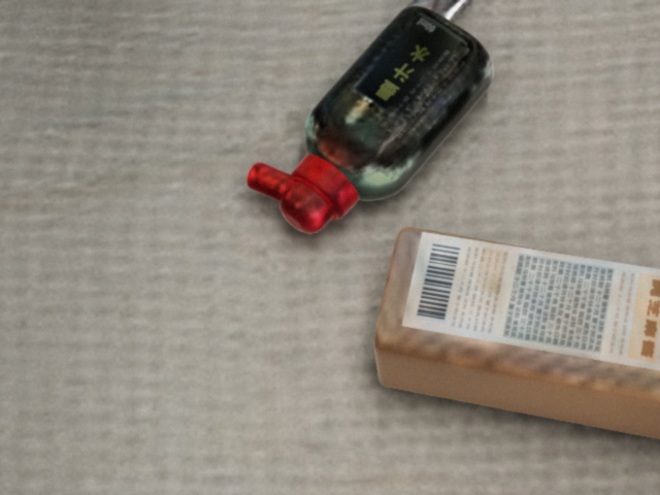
Looking through the camera, the black bottle located at (x=378, y=100) is about 67.6 centimetres away.
The real-world distance between the brown bottle located at (x=493, y=304) and the black bottle located at (x=378, y=100) is approximately 11.1 centimetres.
Measured from the camera, the closer of pixel (x=25, y=167) and the brown bottle located at (x=493, y=304) is the brown bottle located at (x=493, y=304).
Looking through the camera, pixel (x=60, y=455) is about 65.9 centimetres away.
From the lens, pixel (x=606, y=45) is about 71.9 centimetres away.
